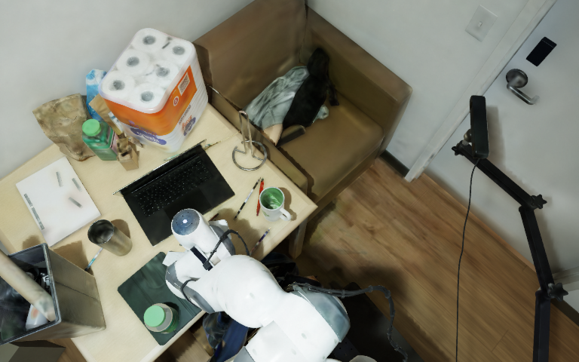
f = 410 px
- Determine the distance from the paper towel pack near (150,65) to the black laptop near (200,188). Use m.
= 0.46
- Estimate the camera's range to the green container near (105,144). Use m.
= 1.45
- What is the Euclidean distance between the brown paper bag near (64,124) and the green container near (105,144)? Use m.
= 0.15
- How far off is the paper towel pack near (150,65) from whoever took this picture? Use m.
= 1.39
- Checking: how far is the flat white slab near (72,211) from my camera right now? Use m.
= 1.47
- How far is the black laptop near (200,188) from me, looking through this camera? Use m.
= 1.52
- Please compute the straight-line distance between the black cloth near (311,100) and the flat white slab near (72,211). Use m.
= 1.13
